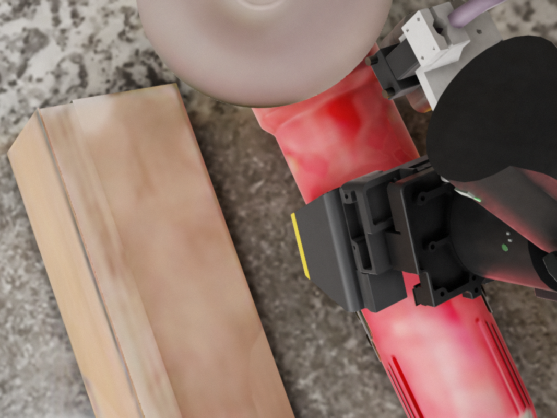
What's nearer the camera in this picture, pixel 30,414 or pixel 445,257? Reply in plain English.
Looks like pixel 445,257.

distance from camera to pixel 146,238 (centimeters)? Reply in plain English.
It's about 49.9 centimeters away.

depth check: pixel 475,255 vs pixel 153,232, which is farther
Reply in plain English.
Farther: pixel 153,232

dist pixel 146,238 to pixel 486,42 (centimeters)? Reply in plain English.
They're about 20.7 centimeters apart.

Tell which is farther away: pixel 486,42 or pixel 469,68. Reply in plain English.
Pixel 486,42 lies farther out.

